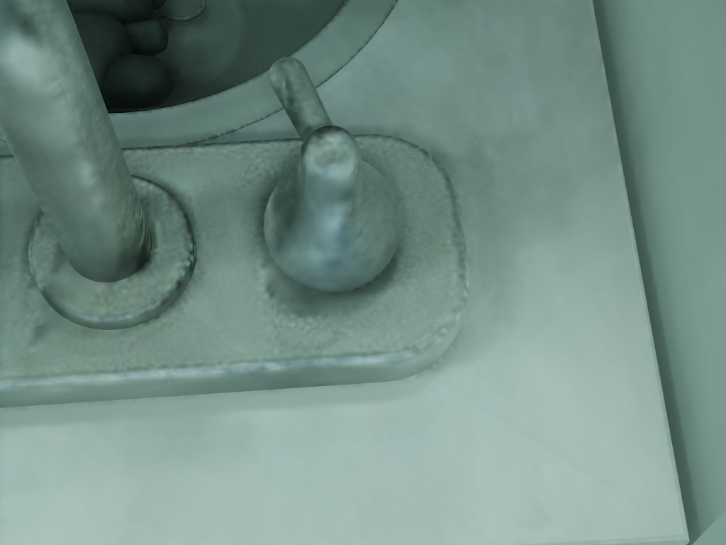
delta depth pixel (361, 74) vs pixel (281, 306)? (in centimeters)

Approx. 4.5 cm

Does pixel (153, 113) appear closer to the camera than the toy tap knob at pixel (338, 223) in this picture?

Nope

distance from camera to pixel (84, 469)? (in centimeters)

Approx. 28.4 cm

Distance from pixel (118, 316) to the toy tap knob at pixel (338, 223)? (in centimeters)

Approx. 5.3 cm

Let me know the depth of pixel (291, 492). (in centimeters)

Approx. 28.2 cm

